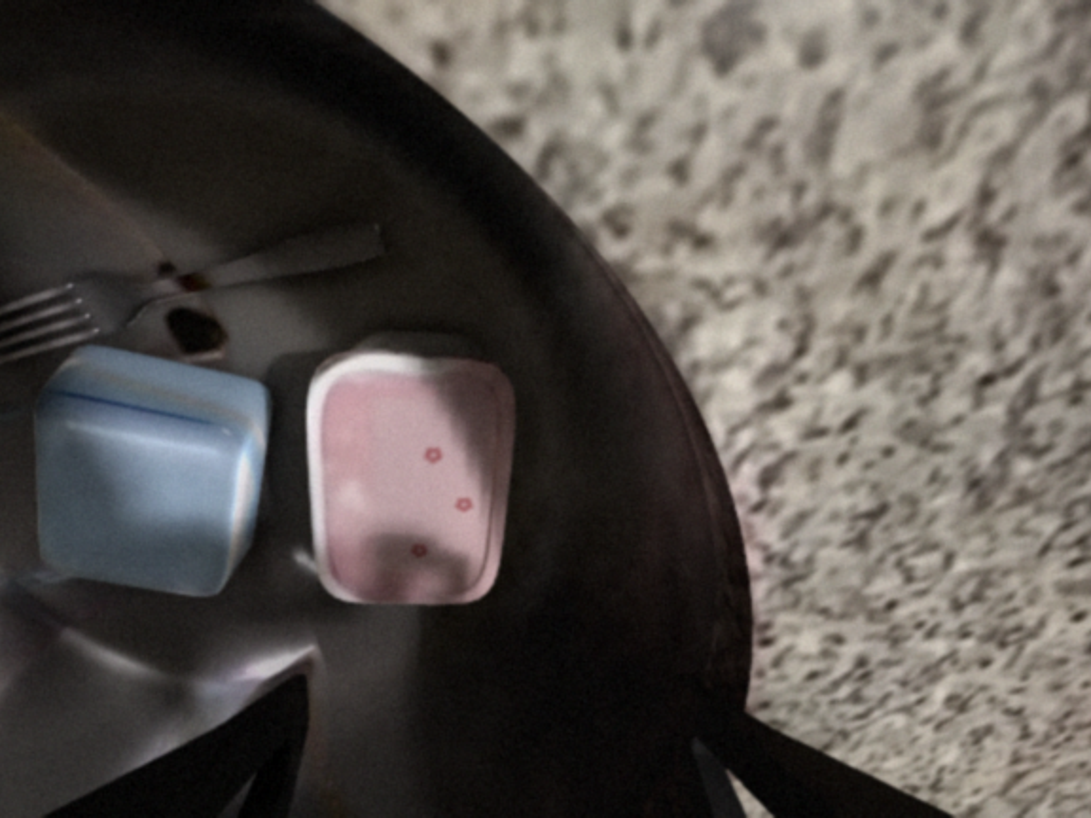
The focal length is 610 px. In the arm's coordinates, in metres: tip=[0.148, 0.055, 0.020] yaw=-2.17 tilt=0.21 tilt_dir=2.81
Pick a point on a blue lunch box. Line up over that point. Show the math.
Blue lunch box: at (125, 430)
Going straight down, the gripper lands at: (473, 502)
Gap right in the image ≈ -0.129 m
Gap up in the image ≈ 0.024 m
Image right, in the arm's axes = (cos(yaw), sin(yaw)) = (cos(-2.17), sin(-2.17)) = (-0.564, -0.826)
Image up, in the arm's axes = (-sin(yaw), cos(yaw)) = (0.826, -0.564)
Move = gap right · image right + gap up · image up = -0.129 · (-0.564, -0.826) + 0.024 · (0.826, -0.564) = (0.093, 0.093) m
Target = tip + move = (0.148, 0.055) + (0.093, 0.093) = (0.241, 0.148) m
Length of the move = √(0.093² + 0.093²) = 0.132 m
Lined up before the move (within 0.02 m)? 0.132 ≥ 0.02, so no
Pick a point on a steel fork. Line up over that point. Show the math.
Steel fork: at (108, 315)
Going straight down, the gripper lands at: (473, 502)
Gap right in the image ≈ -0.142 m
Gap up in the image ≈ 0.058 m
Image right, in the arm's axes = (cos(yaw), sin(yaw)) = (cos(-2.17), sin(-2.17)) = (-0.564, -0.826)
Image up, in the arm's axes = (-sin(yaw), cos(yaw)) = (0.826, -0.564)
Move = gap right · image right + gap up · image up = -0.142 · (-0.564, -0.826) + 0.058 · (0.826, -0.564) = (0.128, 0.085) m
Target = tip + move = (0.148, 0.055) + (0.128, 0.085) = (0.276, 0.140) m
Length of the move = √(0.128² + 0.085²) = 0.154 m
Lined up before the move (within 0.02 m)? 0.154 ≥ 0.02, so no
